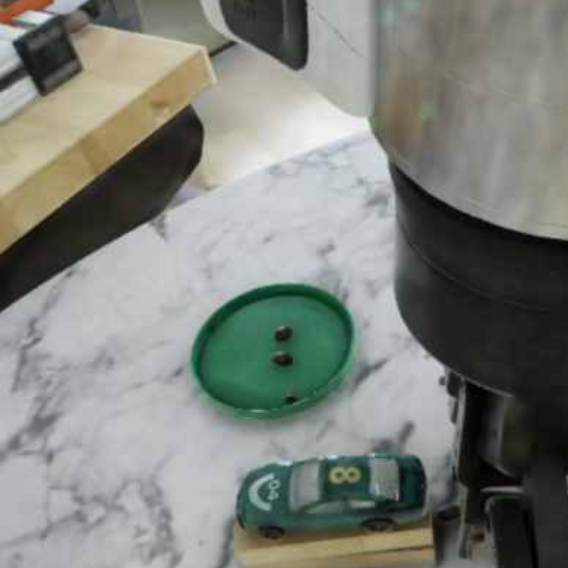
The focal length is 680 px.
| the surface at (435, 150) depth | 4.5 inches |
| the tan block at (404, 558) distance from viewpoint | 9.9 inches |
| depth of the surface at (139, 419) | 13.5 inches |
| distance from camera to the green lid at (251, 369) | 13.6 inches |
| the surface at (347, 428) depth from viewpoint | 12.2 inches |
